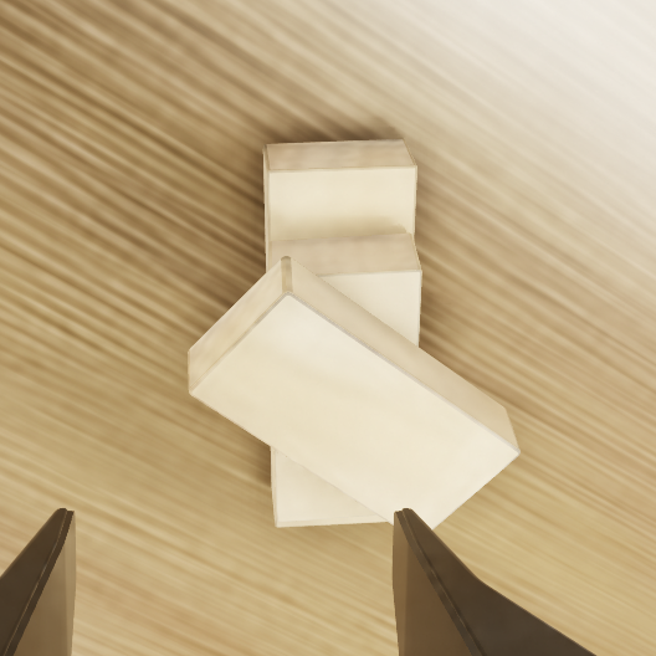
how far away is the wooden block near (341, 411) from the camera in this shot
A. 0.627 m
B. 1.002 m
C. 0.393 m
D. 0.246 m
D
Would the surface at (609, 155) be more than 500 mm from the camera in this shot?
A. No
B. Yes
A
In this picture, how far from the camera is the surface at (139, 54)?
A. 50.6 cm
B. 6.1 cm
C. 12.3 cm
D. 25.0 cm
D
